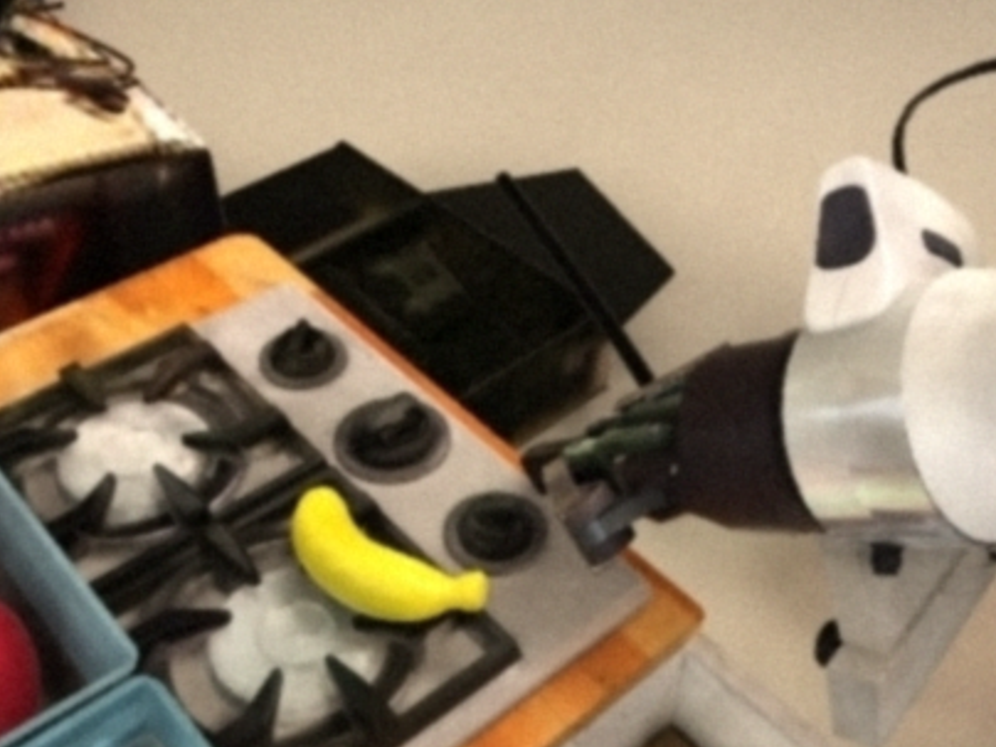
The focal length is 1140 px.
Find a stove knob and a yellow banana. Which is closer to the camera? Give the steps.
Stove knob: pixel (311, 358), depth ≈ 59.9 cm
Yellow banana: pixel (336, 563), depth ≈ 45.6 cm
Compare the depths: 45.6 < 59.9
Closer to the camera: yellow banana
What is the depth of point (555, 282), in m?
1.41
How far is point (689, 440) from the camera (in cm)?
41.2
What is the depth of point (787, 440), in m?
0.37
